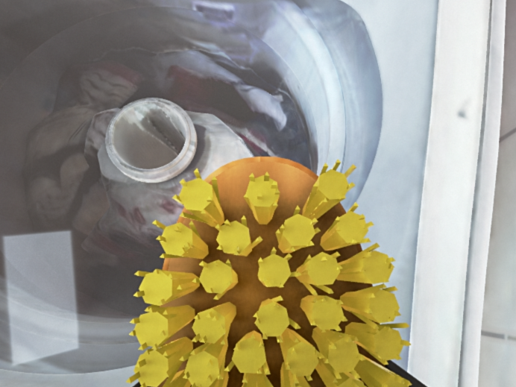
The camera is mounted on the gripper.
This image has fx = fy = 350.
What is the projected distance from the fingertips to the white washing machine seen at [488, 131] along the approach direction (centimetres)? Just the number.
17.2
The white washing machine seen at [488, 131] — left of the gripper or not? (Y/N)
N
